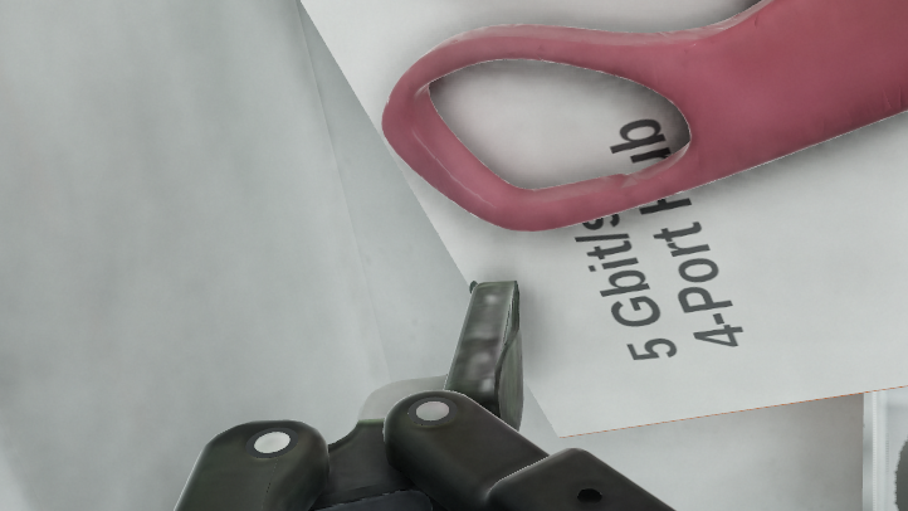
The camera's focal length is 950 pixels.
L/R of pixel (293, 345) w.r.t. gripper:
left
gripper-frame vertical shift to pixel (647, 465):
0.059m down
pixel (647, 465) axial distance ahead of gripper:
0.034m
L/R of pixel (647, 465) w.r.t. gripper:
left
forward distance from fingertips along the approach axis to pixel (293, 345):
0.006m
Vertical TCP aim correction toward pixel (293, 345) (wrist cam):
down
